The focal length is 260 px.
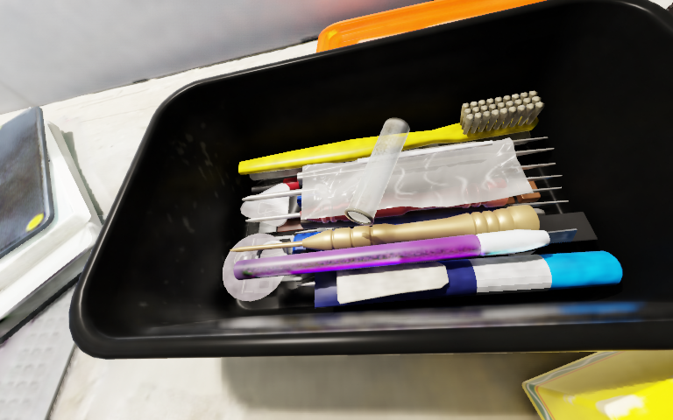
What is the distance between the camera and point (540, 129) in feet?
0.422

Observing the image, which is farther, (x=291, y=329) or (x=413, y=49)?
(x=413, y=49)

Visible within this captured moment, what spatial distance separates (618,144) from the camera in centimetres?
9.4

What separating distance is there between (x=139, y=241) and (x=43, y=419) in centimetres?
11.4

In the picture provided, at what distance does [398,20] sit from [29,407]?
331 millimetres

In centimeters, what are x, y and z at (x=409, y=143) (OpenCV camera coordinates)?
(3.6, -3.2, 12.7)

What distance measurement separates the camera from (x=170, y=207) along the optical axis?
111 millimetres

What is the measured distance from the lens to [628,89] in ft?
0.295

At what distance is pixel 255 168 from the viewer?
14.1 centimetres

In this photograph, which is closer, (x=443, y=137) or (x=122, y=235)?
(x=122, y=235)

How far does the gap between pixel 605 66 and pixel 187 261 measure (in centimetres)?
18.4

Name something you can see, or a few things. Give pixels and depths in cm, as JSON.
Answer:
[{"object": "yellow brush", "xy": [525, 107], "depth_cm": 10.9}, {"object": "white box tray", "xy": [72, 215], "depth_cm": 15.9}]

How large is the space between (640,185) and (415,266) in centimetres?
7.9

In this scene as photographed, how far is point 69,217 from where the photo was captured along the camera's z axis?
15.8cm

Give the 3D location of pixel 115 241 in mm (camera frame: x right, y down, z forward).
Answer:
(-77, 11, 90)

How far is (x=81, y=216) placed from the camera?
0.531 feet

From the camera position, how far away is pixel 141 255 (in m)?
0.096
